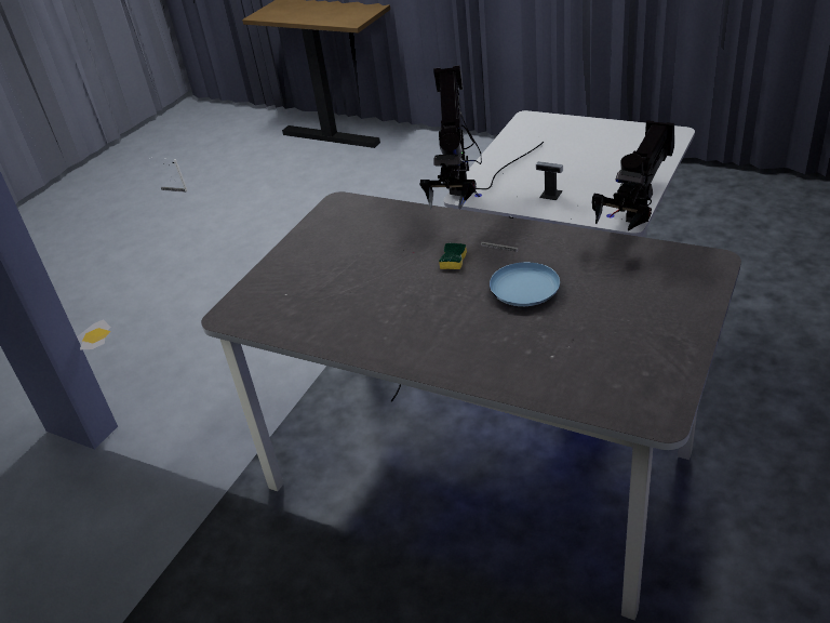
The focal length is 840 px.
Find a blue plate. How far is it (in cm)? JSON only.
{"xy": [510, 290], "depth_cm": 239.5}
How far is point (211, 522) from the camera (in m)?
2.832
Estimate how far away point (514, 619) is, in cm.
242.9
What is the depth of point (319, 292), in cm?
249.8
